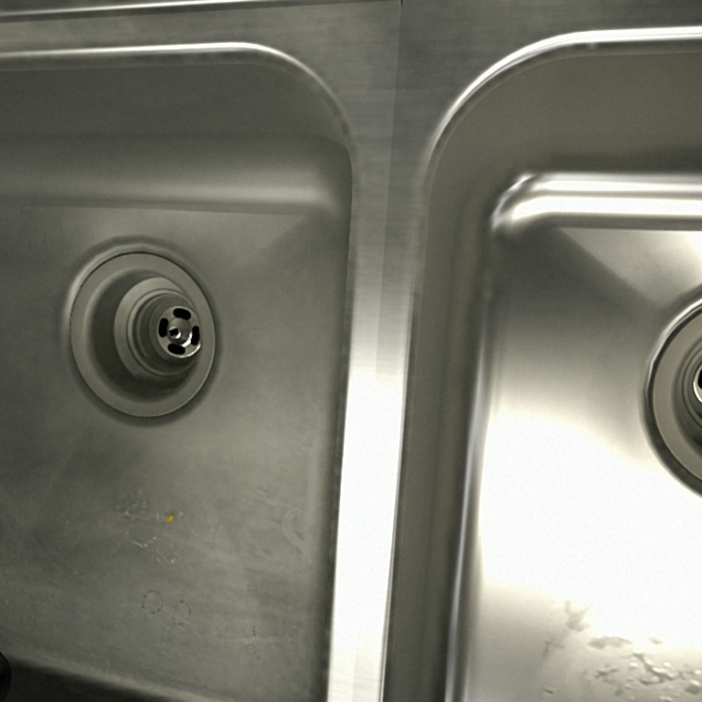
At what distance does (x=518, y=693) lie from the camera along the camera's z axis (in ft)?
1.103

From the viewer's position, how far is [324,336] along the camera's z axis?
0.344 m

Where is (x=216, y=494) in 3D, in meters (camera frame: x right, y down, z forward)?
(-0.091, 0.097, 0.376)

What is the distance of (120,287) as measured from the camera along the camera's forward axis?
40.1 cm

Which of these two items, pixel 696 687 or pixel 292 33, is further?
pixel 696 687

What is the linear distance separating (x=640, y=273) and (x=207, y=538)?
0.316 meters

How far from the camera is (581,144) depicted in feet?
0.908

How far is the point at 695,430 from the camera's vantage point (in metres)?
0.332

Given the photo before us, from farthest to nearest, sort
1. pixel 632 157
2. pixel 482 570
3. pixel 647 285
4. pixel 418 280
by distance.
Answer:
pixel 482 570 → pixel 647 285 → pixel 632 157 → pixel 418 280

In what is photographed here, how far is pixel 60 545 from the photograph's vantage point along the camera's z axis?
41.0 cm

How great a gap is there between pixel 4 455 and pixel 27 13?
0.309 m

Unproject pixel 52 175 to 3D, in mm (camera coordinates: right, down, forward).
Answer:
(-200, -117, 374)

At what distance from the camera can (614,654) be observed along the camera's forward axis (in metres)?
0.322

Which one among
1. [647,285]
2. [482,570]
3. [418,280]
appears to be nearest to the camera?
[418,280]

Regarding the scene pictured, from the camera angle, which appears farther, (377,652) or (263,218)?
(263,218)

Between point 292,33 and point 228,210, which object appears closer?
point 292,33

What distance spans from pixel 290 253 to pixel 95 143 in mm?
138

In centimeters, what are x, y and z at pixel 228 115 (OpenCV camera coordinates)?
(-6.3, -12.0, 28.4)

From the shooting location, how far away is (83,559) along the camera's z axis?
1.331 ft

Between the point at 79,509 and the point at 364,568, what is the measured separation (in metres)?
0.274

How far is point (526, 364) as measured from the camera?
1.040ft

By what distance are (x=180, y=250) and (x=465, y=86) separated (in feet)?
0.761

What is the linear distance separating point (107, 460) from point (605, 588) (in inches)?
13.12
